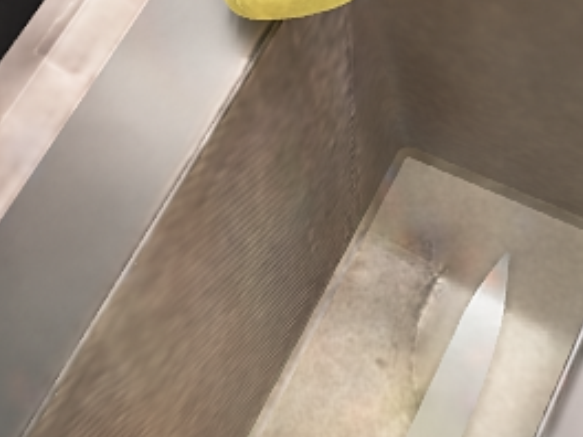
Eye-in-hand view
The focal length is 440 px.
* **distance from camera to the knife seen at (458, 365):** 40.4 cm.
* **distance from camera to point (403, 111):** 39.0 cm.
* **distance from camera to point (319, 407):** 44.9 cm.
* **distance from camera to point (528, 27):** 21.0 cm.
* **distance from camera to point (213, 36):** 21.5 cm.
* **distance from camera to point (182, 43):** 22.1 cm.
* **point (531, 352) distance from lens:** 39.5 cm.
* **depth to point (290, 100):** 24.3 cm.
